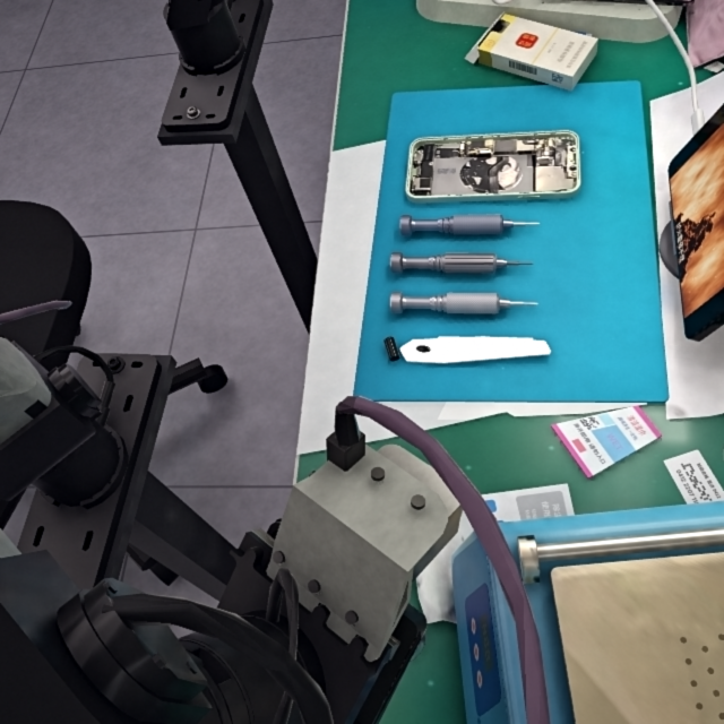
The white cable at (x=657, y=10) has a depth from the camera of 579 mm.
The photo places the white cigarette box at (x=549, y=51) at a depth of 707 mm.
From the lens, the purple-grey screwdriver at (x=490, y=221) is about 624 mm away.
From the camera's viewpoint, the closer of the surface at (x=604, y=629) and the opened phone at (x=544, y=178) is the surface at (x=604, y=629).
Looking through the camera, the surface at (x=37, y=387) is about 440 mm away.
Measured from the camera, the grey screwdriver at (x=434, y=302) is 597 mm away.
